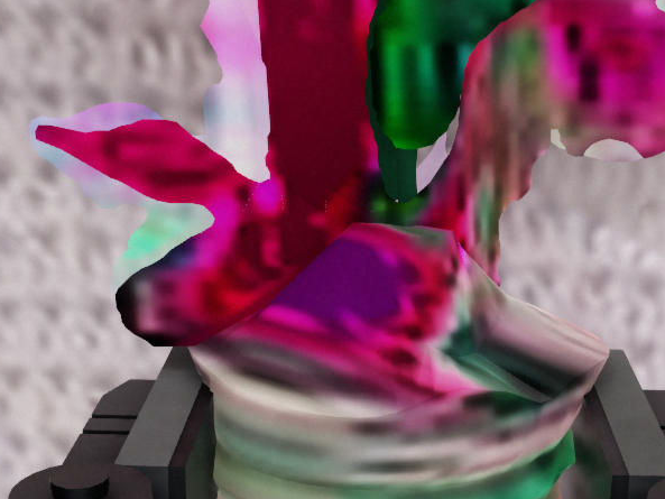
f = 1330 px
Where along the depth axis is the spot at pixel 390,155, counting from the camera? Round it.
Answer: 14 cm
Where along the depth axis is the spot at pixel 149,498, counting from the camera? Round it.
Answer: 11 cm
Where along the depth axis is the spot at pixel 251,206, counting from the camera? Round it.
Answer: 14 cm
Where along the depth axis is the spot at pixel 227,307, counting from the camera? Round it.
Answer: 14 cm
Where along the depth axis is the spot at pixel 310,427, counting from the camera? Round it.
Answer: 13 cm
